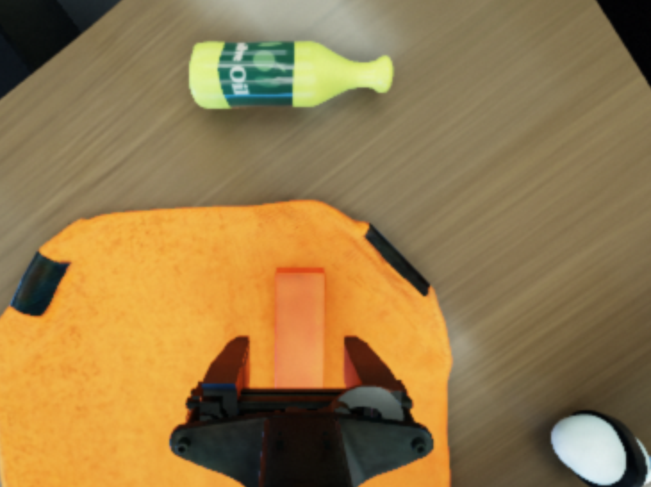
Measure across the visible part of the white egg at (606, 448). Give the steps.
True span: about 4.0 cm
Edge pixels: (576, 476), (629, 428)
Span in the image = sqrt((629 - 576)^2 + (476 - 428)^2) = 72 px
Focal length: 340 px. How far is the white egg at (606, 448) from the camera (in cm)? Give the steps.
Distance from the camera = focal length * true span / span in the image = 340 * 4.0 / 72 = 18.9 cm
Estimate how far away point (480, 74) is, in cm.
20.0
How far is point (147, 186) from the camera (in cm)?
20.8
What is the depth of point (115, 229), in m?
0.21
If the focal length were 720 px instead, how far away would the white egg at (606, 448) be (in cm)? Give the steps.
Distance from the camera = focal length * true span / span in the image = 720 * 4.0 / 72 = 40.0 cm
